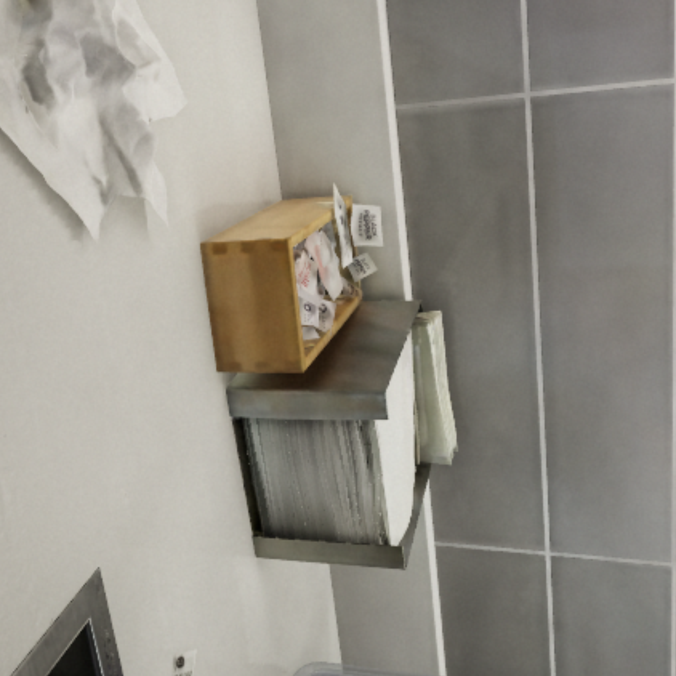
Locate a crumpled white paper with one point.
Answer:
(84, 48)

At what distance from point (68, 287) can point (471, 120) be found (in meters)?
0.382

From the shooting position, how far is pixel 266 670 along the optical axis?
0.648 m

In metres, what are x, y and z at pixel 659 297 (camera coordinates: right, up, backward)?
(0.248, 0.033, -0.665)

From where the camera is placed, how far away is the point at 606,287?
2.205 ft

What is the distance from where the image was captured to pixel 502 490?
0.763 metres

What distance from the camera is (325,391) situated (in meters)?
0.552

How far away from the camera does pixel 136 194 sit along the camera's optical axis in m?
0.396

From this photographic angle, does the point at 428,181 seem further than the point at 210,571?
Yes

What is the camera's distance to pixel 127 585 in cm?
44.1

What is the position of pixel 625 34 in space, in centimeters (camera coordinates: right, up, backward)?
(20.6, 21.8, -60.1)

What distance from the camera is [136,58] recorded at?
38.1 cm

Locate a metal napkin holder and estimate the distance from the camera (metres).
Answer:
(358,372), 0.572 metres

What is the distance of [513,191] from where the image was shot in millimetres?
663

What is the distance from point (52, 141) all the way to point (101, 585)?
0.712 feet

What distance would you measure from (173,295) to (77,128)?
14.8 centimetres

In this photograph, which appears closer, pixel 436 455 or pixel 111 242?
pixel 111 242

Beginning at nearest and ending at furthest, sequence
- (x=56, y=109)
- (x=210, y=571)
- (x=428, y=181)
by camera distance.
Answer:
1. (x=56, y=109)
2. (x=210, y=571)
3. (x=428, y=181)

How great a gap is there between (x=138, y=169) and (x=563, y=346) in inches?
16.76
